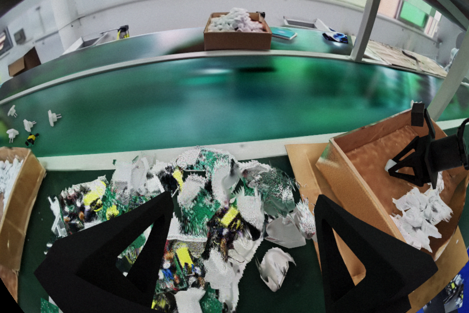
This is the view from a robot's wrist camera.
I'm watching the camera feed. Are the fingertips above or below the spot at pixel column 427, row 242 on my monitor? above
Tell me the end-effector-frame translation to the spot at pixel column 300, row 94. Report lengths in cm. right: 12.8cm, down: 3.4cm, forward: 41.4cm
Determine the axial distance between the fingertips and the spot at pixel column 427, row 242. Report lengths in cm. 1.8cm
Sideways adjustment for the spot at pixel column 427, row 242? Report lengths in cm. right: 28.5cm
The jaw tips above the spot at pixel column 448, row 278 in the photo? yes
